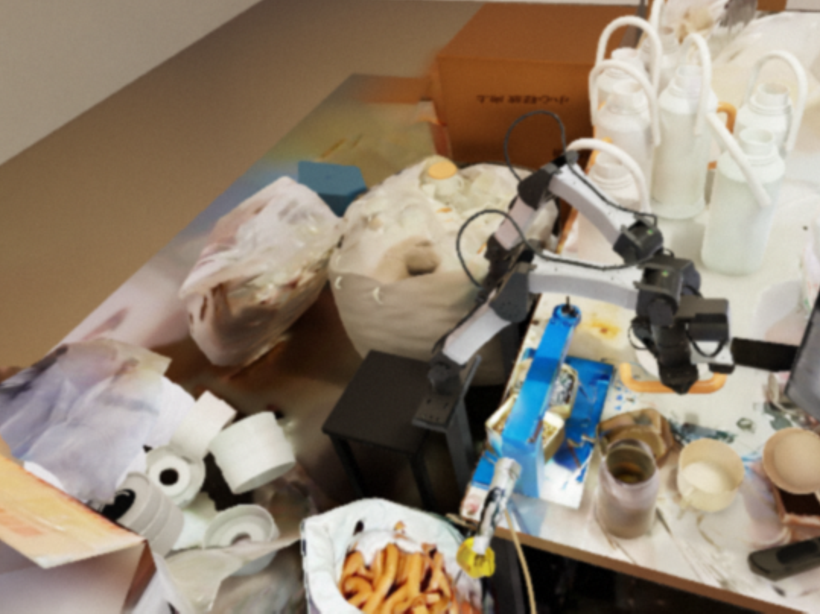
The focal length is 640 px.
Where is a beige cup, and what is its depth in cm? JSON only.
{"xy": [702, 485], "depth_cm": 117.8}
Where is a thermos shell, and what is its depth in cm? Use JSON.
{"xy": [747, 230], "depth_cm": 147.5}
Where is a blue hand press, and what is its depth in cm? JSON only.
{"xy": [586, 414], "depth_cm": 131.0}
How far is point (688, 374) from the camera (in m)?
1.090
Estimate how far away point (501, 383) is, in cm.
221.4
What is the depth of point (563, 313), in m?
1.286
